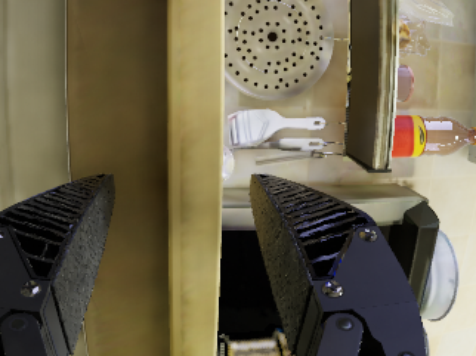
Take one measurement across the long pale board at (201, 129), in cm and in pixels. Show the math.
True span ≈ 1.6 cm
Opposite edges: (168, 129), (223, 129)
Apparent span = 223 - 168 = 55 px
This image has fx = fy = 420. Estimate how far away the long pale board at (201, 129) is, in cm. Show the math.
Distance = focal length · true span / apparent span = 420 · 1.6 / 55 = 12.2 cm
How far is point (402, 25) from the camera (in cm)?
64.4
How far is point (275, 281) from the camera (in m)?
0.115
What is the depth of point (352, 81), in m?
0.761
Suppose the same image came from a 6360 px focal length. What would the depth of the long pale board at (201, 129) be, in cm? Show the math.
Distance = focal length · true span / apparent span = 6360 · 1.6 / 55 = 185.0 cm
